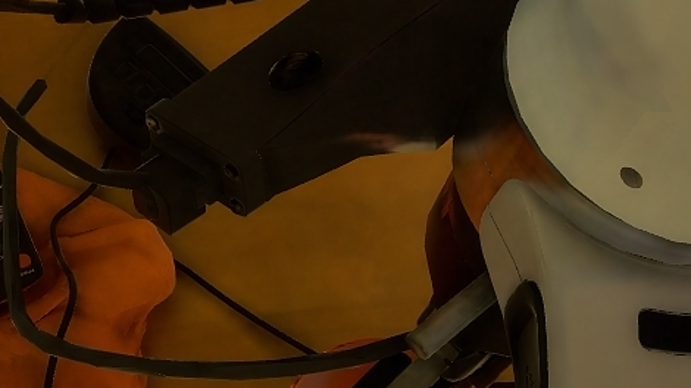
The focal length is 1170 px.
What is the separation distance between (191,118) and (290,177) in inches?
1.27

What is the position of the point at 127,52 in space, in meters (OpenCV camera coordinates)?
(-0.122, -0.079, 0.648)

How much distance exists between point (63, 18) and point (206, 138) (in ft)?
0.400

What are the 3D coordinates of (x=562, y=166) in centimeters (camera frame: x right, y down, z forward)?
(5.0, -0.6, 28.0)

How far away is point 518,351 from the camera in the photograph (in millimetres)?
302

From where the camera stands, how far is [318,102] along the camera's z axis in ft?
1.084

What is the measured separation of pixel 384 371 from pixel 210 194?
0.348 feet

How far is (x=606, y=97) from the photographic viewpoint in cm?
26.2

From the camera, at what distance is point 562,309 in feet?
0.933

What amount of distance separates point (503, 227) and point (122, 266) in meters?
0.321

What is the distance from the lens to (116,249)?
0.599 meters

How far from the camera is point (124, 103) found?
25.16 inches

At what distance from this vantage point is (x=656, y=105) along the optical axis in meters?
0.249

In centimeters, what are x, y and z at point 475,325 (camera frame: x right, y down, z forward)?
(3.9, 4.0, 36.4)

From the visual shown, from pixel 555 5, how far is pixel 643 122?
3.7 centimetres

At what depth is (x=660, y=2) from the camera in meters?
0.231

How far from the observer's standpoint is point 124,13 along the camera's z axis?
0.436 metres
